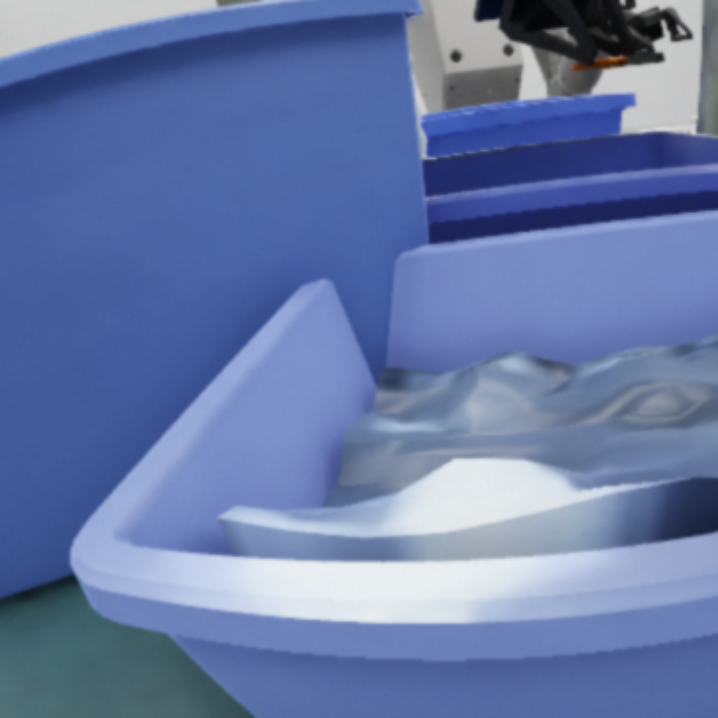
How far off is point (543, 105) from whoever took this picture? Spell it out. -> Sixteen inches.
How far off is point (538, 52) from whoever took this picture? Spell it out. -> Forty-nine inches.
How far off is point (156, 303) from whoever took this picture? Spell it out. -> Four inches.
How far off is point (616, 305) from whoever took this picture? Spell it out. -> Four inches.
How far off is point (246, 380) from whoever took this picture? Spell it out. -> Three inches.
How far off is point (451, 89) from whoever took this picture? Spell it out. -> Forty-two inches.
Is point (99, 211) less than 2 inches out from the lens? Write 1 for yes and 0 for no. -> 0
